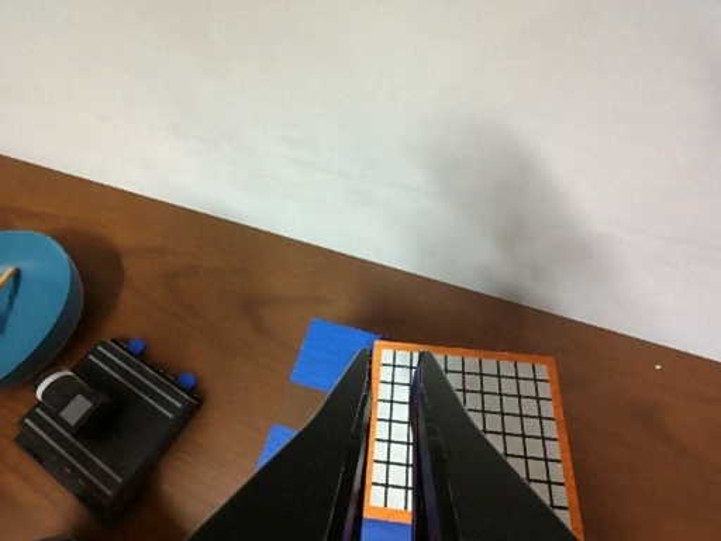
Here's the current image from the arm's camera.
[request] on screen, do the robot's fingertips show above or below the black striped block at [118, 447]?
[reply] above
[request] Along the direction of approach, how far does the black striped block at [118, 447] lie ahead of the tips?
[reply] approx. 10.1 centimetres
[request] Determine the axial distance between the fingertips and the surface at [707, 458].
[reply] approx. 14.5 centimetres
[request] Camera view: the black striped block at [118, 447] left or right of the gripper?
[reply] left
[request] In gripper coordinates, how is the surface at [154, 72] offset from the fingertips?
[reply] 20.5 centimetres left, 6.8 centimetres up, 25.0 centimetres forward
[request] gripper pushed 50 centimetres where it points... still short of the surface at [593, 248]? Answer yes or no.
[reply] no
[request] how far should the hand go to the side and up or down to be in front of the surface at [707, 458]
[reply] 29.7 centimetres right, 23.7 centimetres down
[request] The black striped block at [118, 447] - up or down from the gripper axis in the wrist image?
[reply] down
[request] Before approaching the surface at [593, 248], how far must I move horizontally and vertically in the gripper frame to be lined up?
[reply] 16.7 centimetres right, 5.8 centimetres down
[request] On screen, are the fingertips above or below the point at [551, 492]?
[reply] above
